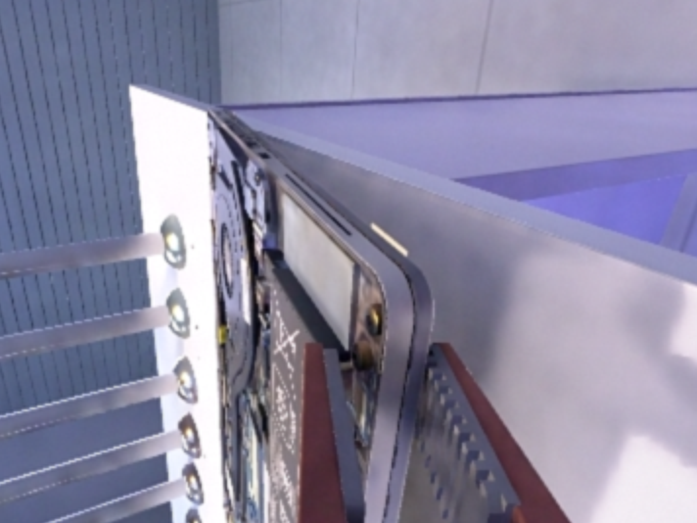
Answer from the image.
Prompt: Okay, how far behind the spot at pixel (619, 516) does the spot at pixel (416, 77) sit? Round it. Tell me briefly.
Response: Estimated 153 centimeters.

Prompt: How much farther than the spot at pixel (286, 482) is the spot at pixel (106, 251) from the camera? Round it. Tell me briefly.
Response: Around 24 centimeters deeper.

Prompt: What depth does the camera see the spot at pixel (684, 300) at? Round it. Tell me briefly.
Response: Looks like 11 centimeters.

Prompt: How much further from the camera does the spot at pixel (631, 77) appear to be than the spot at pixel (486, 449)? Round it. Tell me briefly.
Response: The spot at pixel (631, 77) is farther by 108 centimeters.

